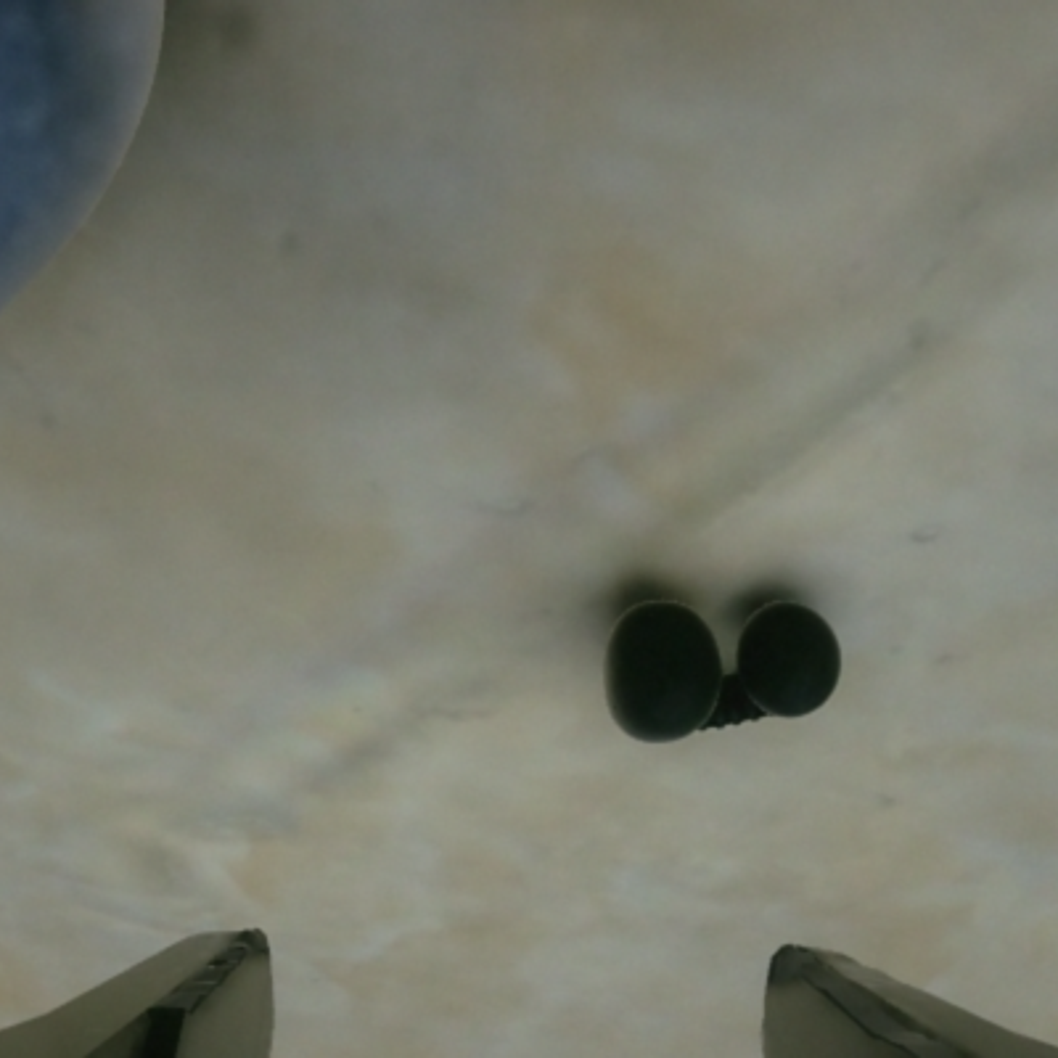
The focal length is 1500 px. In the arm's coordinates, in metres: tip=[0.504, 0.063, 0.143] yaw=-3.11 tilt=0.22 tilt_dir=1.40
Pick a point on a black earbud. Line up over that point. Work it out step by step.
Black earbud: at (646, 694)
Where the gripper would land: (526, 520)
Offset right in the picture ≈ 0.014 m
Offset up in the picture ≈ -0.011 m
Picture right, in the arm's axes = (cos(yaw), sin(yaw)) = (cos(-3.11), sin(-3.11)) = (-1.000, -0.032)
Picture up, in the arm's axes = (-sin(yaw), cos(yaw)) = (0.032, -1.000)
Move = offset right × picture right + offset up × picture up = 0.014 × (-1.000, -0.032) + (-0.011) × (0.032, -1.000) = (-0.014, 0.011) m
Target = tip + move = (0.504, 0.063) + (-0.014, 0.011) = (0.490, 0.074) m
Distance to move = √((-0.014)² + 0.011²) = 0.018 m
Lined up before moving (within 0.02 m)? 0.018 < 0.02, so yes
